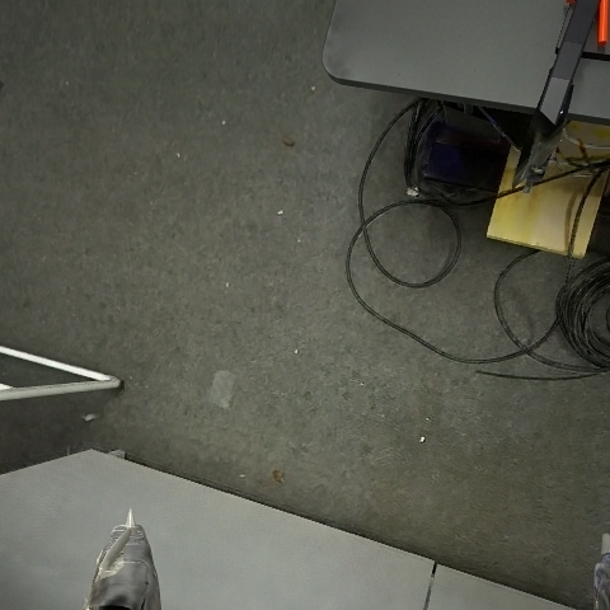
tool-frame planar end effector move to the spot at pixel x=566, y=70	Right by 0.195 meters, then up by 0.174 meters.
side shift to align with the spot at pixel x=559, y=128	Right by 0.195 meters.
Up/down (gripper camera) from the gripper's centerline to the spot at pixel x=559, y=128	Up.
